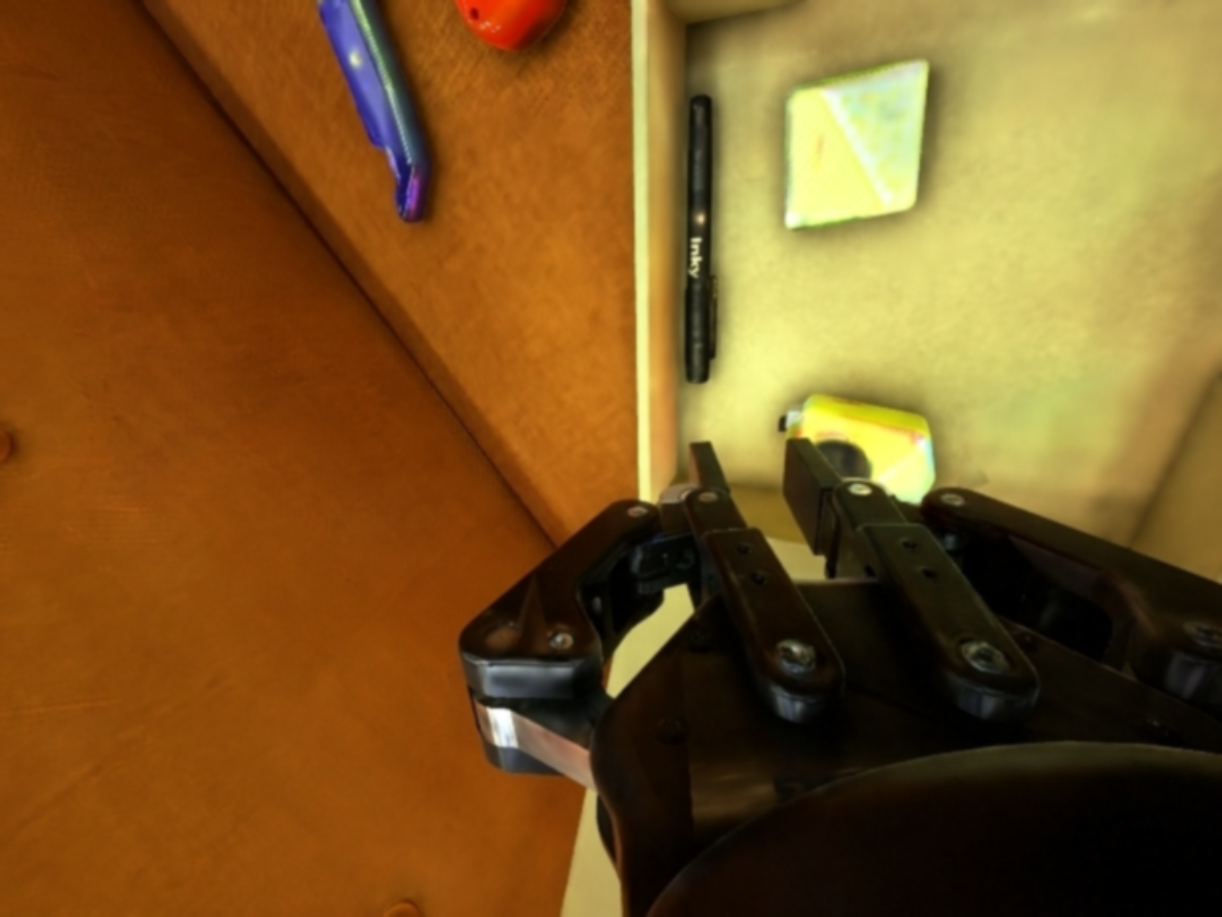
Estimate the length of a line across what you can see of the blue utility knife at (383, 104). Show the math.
Physical size ≈ 3.5 cm
Opposite edges: (359, 114), (412, 94)
Size in pixels = √((412 - 359)² + (114 - 94)²) = 57 px
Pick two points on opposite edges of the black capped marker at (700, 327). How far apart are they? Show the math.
Physical size ≈ 5.0 cm
Opposite edges: (700, 289), (700, 383)
Size in pixels = 383 - 289 = 94 px
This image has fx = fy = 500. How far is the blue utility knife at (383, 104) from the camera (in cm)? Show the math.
Depth = focal length · physical size / size in pixels = 500 · 3.5 / 57 = 30.7 cm
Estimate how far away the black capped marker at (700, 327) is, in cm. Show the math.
Depth = focal length · physical size / size in pixels = 500 · 5.0 / 94 = 26.6 cm
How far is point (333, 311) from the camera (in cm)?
37.2
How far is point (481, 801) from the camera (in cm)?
31.6
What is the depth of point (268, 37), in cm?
32.9
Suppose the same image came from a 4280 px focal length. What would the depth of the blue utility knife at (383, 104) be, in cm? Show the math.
Depth = focal length · physical size / size in pixels = 4280 · 3.5 / 57 = 262.8 cm
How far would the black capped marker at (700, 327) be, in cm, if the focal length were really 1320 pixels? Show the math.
Depth = focal length · physical size / size in pixels = 1320 · 5.0 / 94 = 70.2 cm
